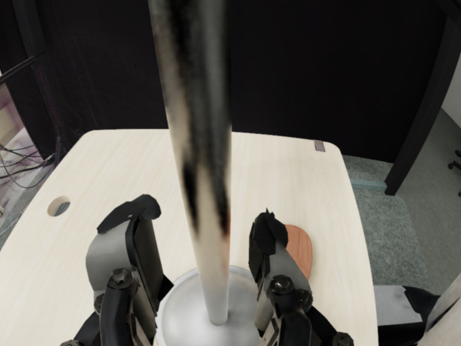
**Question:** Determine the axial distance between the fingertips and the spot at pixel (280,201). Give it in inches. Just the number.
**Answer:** 7.8

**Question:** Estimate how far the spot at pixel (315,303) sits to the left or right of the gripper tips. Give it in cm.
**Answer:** right 13.3

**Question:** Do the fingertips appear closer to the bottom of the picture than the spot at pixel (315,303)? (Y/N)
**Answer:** N

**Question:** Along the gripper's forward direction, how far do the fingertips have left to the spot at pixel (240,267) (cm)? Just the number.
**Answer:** 9.2

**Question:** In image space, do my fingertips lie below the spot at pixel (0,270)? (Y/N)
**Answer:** N

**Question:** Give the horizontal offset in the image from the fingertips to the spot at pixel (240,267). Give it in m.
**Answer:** right 0.045

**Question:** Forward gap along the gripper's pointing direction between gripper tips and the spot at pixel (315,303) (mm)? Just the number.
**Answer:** 32

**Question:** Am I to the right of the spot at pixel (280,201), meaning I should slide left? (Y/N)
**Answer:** N

